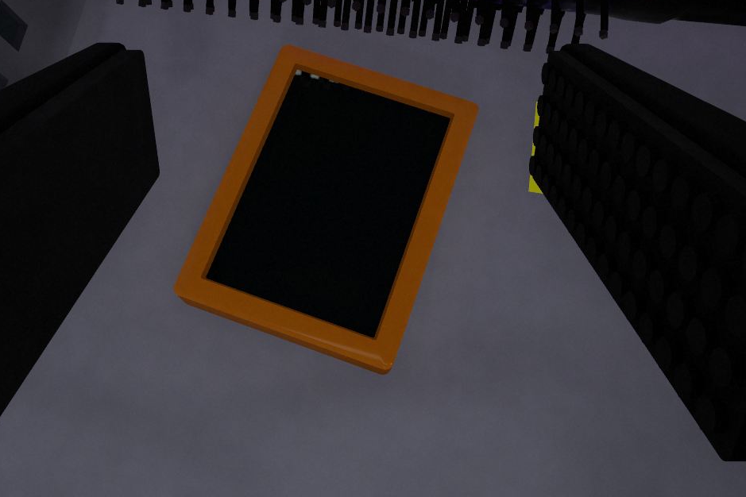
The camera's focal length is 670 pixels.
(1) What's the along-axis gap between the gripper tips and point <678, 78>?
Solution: 1.2 inches
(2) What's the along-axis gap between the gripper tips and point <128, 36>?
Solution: 1.5 inches
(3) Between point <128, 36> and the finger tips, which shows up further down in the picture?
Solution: the finger tips
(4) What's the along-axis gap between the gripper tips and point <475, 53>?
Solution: 1.4 inches
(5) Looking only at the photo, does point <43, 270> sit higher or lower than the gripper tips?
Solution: lower
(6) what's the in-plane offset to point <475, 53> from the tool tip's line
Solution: right 1.1 inches, up 0.0 inches
